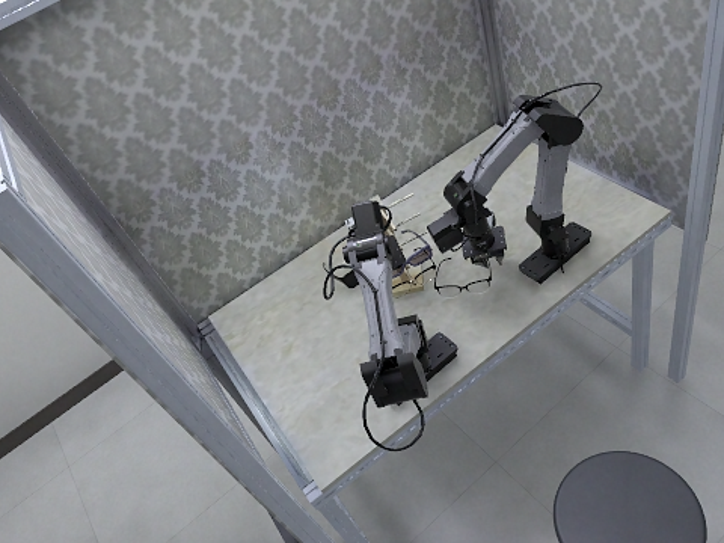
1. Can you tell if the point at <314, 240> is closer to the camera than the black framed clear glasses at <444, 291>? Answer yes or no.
no
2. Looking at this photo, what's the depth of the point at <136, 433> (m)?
2.56 metres
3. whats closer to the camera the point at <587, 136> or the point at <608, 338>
the point at <587, 136>
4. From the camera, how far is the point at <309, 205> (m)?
1.81 metres
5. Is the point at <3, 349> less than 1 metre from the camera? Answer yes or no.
no
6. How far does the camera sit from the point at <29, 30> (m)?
1.24 metres
